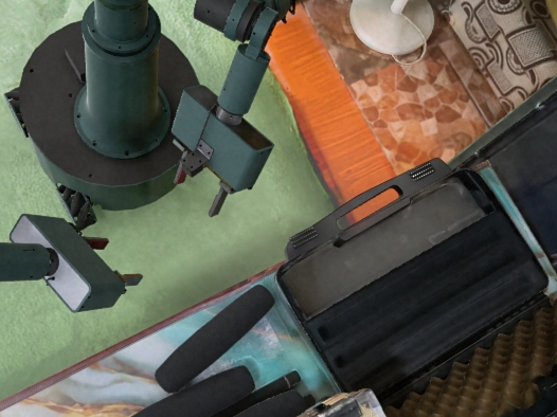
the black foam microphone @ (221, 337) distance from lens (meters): 1.0
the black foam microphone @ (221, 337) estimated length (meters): 0.2
